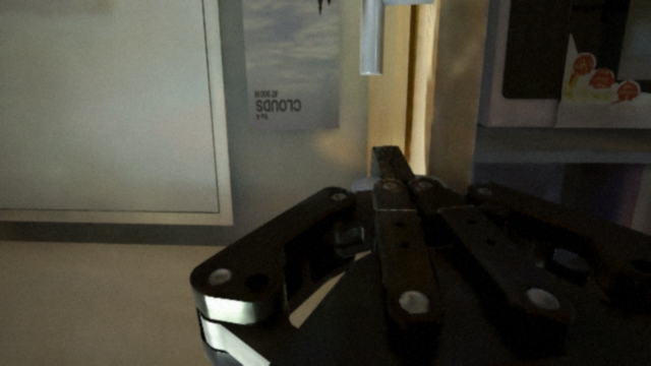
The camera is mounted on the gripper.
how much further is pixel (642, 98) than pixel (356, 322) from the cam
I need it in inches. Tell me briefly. I'd say 17.5 inches.
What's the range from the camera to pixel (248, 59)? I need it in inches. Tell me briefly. 46.8 inches or so.
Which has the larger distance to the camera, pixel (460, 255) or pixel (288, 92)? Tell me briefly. Pixel (288, 92) lies farther out.
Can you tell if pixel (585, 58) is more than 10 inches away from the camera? Yes
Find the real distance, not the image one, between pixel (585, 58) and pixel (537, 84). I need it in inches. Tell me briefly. Straight line: 2.7 inches.
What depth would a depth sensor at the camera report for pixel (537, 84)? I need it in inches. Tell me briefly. That's 21.3 inches.
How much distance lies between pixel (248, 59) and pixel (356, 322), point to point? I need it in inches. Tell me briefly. I get 48.2 inches.
